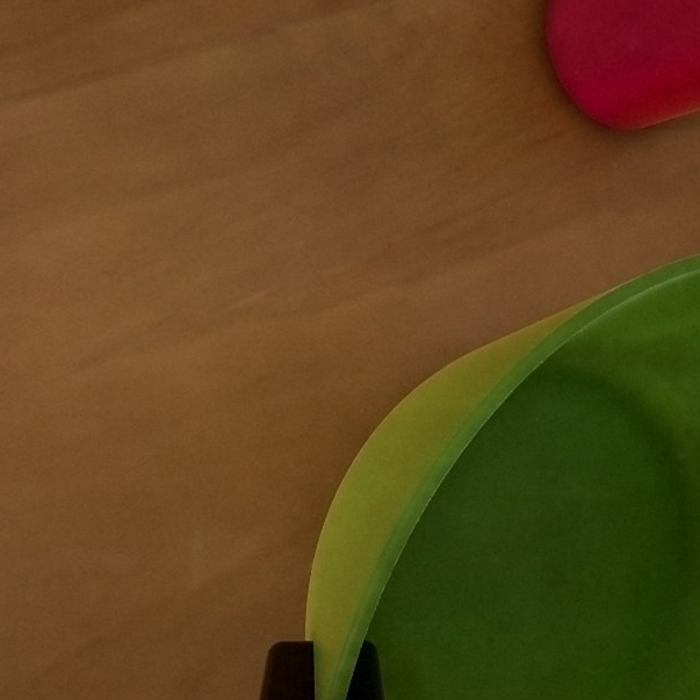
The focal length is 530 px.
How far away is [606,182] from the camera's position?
0.172m

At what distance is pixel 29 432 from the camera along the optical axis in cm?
12.0

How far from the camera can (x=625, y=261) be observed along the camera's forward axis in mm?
175

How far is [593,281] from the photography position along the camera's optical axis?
171mm

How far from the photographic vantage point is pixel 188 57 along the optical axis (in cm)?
13.2

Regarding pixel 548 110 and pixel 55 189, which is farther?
pixel 548 110

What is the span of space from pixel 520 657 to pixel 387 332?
0.083 metres

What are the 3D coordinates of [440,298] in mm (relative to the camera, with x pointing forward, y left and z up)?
(154, -26, 15)

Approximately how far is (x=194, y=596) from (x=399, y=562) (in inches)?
2.46

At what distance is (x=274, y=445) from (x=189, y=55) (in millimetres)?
101

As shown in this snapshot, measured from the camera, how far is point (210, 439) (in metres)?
0.133

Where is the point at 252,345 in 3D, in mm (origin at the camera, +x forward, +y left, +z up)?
(137, 26, 1)

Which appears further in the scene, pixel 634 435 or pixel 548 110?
pixel 548 110

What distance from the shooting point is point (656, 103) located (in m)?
0.152

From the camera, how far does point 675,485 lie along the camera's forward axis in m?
0.121

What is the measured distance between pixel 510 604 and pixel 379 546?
0.240 feet

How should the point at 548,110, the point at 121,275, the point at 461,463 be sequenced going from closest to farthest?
the point at 461,463 → the point at 121,275 → the point at 548,110

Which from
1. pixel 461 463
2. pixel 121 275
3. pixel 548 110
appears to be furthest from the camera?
pixel 548 110

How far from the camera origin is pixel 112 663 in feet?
0.411

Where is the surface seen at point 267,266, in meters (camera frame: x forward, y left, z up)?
(0.138, 0.022, 0.022)

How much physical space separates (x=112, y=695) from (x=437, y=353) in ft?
0.399

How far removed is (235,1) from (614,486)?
0.487 ft

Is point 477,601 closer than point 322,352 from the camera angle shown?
Yes
